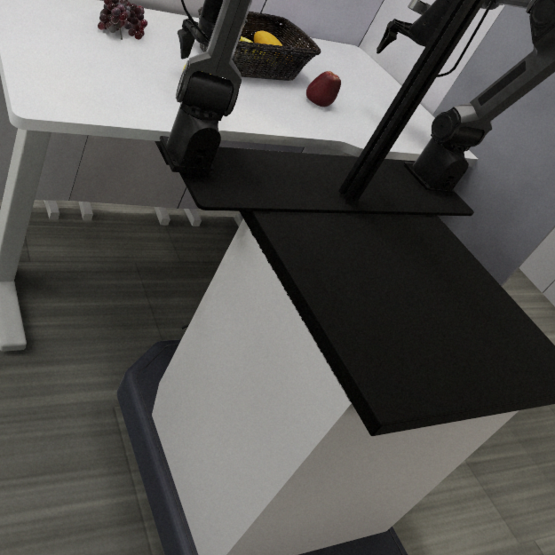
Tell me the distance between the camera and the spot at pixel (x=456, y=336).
1.11m
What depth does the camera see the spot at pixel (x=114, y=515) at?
1.44m
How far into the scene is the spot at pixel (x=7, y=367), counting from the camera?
1.55m
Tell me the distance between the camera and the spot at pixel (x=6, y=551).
1.29m
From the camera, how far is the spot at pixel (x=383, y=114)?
1.70m
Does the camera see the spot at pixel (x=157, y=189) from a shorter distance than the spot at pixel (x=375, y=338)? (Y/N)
N
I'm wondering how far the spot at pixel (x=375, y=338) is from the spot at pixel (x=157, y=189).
1.31m
